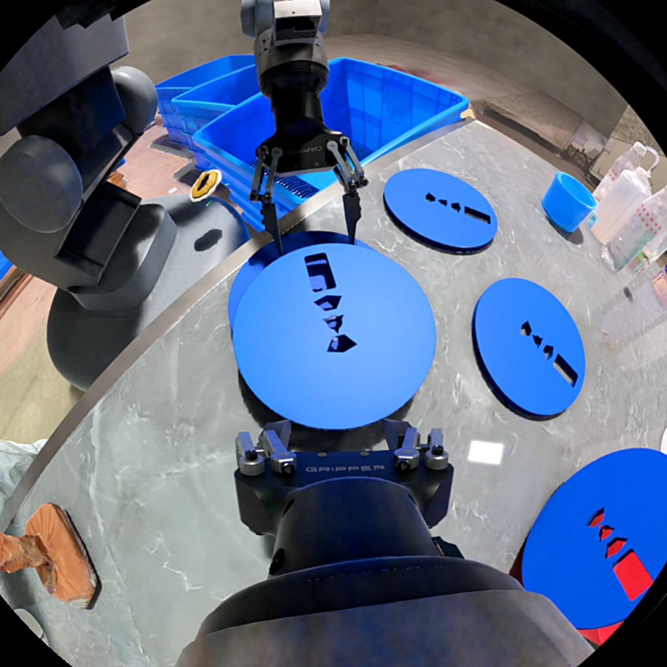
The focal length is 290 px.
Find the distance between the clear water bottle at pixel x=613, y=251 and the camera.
345 mm

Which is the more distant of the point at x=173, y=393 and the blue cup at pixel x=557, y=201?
the blue cup at pixel x=557, y=201

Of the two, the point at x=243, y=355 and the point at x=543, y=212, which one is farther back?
the point at x=543, y=212

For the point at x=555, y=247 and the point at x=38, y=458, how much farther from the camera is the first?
165 mm

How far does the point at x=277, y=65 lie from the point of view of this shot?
186 mm

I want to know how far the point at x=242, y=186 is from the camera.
651 mm

